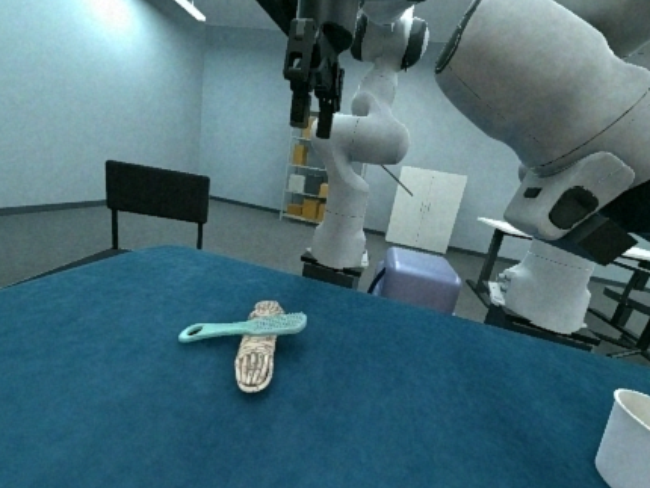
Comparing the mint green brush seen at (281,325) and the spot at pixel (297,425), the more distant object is the mint green brush seen at (281,325).
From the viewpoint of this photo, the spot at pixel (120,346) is 32.1 cm away.
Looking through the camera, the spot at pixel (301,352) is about 36.1 cm away.
